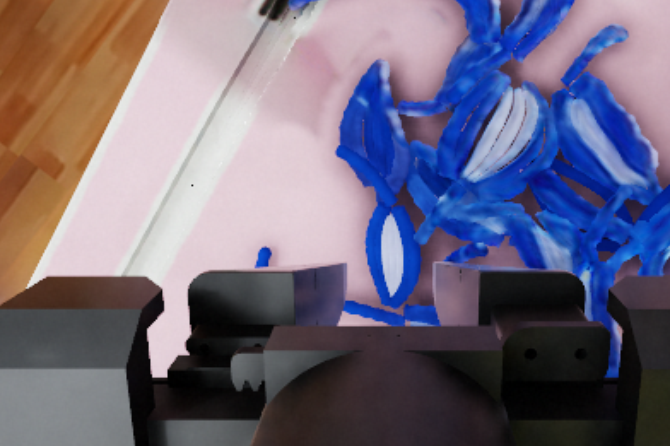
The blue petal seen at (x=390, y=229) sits 0.021 m from the gripper's fingertips.
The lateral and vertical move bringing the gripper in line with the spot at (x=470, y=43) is 0.034 m to the right and 0.091 m up.
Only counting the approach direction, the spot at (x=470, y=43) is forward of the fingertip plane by 0.025 m.
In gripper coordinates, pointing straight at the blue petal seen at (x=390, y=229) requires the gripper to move up.
